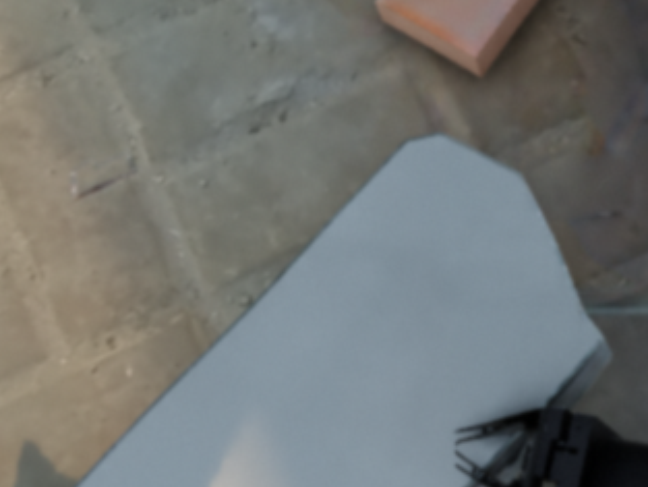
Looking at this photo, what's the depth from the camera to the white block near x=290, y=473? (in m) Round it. Roughly 1.4 m
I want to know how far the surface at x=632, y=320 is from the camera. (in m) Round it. Roughly 1.5 m
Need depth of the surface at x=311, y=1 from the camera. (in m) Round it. Roughly 1.6 m
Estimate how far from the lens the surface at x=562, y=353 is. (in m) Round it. Roughly 1.4 m
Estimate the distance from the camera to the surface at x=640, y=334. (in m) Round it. Roughly 1.5 m
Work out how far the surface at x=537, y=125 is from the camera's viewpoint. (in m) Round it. Roughly 1.6 m
